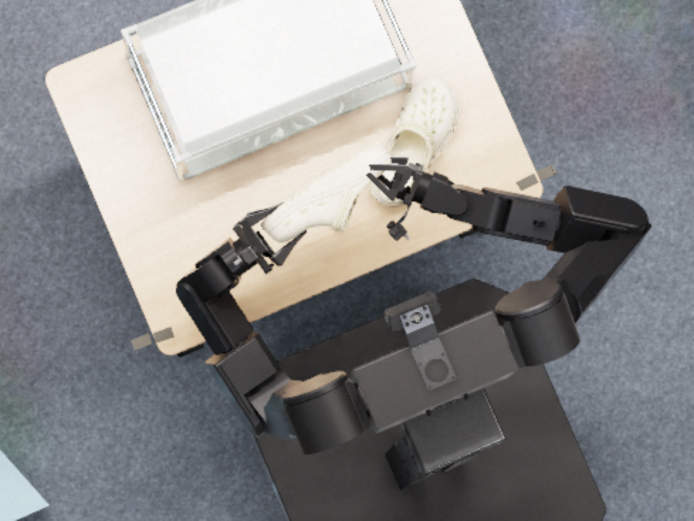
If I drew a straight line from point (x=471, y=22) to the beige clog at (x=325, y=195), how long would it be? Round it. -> 1.1 m.
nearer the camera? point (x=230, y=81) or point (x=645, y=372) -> Point (x=230, y=81).
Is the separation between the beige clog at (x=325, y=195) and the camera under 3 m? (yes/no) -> No.
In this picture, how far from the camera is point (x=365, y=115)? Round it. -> 4.7 m.
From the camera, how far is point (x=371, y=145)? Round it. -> 4.4 m.
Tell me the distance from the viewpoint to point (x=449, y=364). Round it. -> 4.1 m.
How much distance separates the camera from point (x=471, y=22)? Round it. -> 5.3 m.
